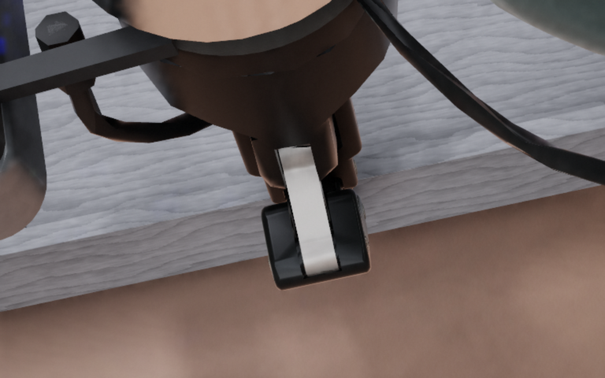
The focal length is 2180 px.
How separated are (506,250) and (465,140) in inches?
2.06

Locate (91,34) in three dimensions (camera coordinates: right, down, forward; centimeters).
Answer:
(-7.5, -5.5, 77.0)

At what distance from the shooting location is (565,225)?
28.59 inches

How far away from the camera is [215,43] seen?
533 millimetres

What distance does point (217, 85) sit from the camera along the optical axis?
558 millimetres

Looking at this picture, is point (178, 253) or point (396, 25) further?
point (178, 253)

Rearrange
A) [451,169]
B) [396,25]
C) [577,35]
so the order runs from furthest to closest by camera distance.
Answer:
[451,169] → [396,25] → [577,35]

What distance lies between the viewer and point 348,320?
722mm

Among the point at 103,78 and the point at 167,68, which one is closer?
the point at 167,68

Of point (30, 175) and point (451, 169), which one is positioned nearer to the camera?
point (30, 175)

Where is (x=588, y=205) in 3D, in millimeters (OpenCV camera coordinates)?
(96, 5, 728)

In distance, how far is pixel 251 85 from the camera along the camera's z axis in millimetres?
556

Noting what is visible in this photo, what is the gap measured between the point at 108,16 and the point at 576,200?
17.9 cm

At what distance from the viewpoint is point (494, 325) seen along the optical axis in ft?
2.343

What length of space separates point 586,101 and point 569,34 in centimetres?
32.4

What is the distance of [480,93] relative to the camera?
29.05 inches

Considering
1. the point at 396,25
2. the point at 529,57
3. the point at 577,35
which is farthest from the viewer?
the point at 529,57

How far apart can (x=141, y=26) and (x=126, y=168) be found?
22.5cm

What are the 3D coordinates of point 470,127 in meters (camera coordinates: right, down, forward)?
(0.057, -0.021, 0.732)

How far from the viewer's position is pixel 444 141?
0.691m

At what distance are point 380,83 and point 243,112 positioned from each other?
182 mm

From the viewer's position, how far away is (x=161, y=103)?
29.64 inches

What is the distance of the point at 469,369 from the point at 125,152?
0.140 meters
